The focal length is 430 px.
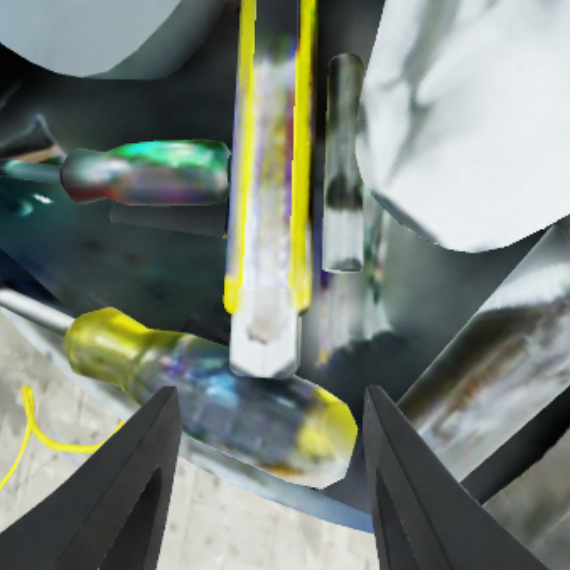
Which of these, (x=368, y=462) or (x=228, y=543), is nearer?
(x=368, y=462)

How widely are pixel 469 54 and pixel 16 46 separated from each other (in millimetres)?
132

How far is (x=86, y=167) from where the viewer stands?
0.149m

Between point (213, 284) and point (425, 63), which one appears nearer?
point (425, 63)

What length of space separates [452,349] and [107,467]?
9.4 centimetres

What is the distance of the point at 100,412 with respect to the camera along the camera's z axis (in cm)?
112.3

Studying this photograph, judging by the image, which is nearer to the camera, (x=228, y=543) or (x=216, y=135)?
(x=216, y=135)

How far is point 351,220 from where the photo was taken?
0.383 ft

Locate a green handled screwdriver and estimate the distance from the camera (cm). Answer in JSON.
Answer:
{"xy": [157, 169], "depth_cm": 14.1}

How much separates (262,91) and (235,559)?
118.5 cm

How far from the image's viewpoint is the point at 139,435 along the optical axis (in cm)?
8.0

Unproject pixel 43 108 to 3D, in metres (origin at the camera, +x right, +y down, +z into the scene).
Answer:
(-0.107, -0.080, 0.177)

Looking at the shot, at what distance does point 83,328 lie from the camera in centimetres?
15.2

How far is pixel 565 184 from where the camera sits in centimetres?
8.2

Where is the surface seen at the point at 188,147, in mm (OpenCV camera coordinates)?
(-34, -49, 140)

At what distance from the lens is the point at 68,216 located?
0.180 metres

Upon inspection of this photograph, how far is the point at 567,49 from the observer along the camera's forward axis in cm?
6.9

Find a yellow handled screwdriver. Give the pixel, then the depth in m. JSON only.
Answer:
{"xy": [270, 415], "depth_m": 0.136}

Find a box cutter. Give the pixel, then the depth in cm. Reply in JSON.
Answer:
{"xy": [263, 150], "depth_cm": 12.7}

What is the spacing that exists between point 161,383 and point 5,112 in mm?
142
